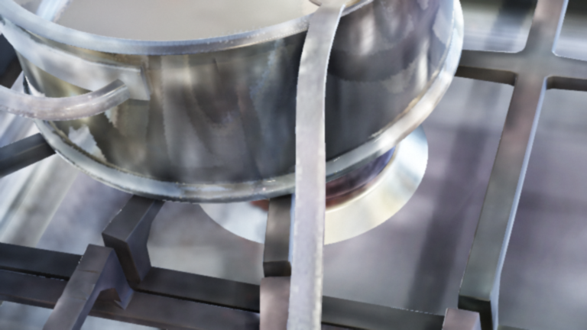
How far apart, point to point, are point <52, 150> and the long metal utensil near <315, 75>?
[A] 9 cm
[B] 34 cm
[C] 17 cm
[C] 17 cm
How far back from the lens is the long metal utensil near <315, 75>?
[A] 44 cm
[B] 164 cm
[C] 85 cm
[A] 44 cm
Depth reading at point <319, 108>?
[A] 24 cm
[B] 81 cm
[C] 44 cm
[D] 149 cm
[C] 44 cm
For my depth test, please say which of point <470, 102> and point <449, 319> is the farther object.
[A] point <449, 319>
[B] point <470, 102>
[B] point <470, 102>
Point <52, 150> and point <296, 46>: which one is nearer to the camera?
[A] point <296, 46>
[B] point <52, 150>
[A] point <296, 46>
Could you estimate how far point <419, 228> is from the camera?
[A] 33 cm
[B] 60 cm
[B] 60 cm
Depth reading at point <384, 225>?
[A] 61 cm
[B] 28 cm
[A] 61 cm
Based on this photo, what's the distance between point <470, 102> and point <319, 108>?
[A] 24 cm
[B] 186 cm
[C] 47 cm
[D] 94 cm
[A] 24 cm
